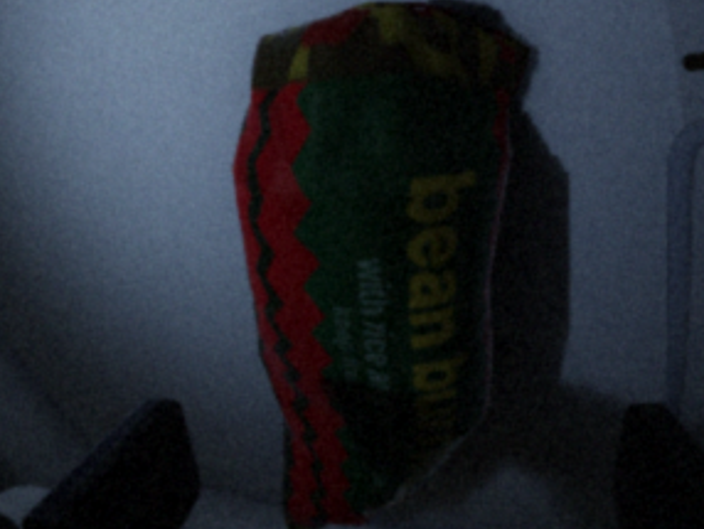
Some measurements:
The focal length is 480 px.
Give me the direct distance from the surface at (156, 436) to the green red food pack at (422, 114). No need to be exact.
Answer:
7 cm
what depth is the green red food pack at (422, 114) at
No need to be exact.
Answer:
8 cm
please estimate depth for the surface at (6, 449)
No need to be exact.
Answer:
34 cm
camera distance: the surface at (304, 301) less than the surface at (220, 116)? True or false?
Answer:
true
what depth is the surface at (156, 436) at
No need to be exact.
Answer:
7 cm
Estimate how far the surface at (220, 116) lies from the surface at (304, 301) in the physical scene. No need to be exact.
Answer:
7 cm
Checking: how far is the surface at (646, 60) from my camera right now? No need to be exact.
Answer:
8 cm
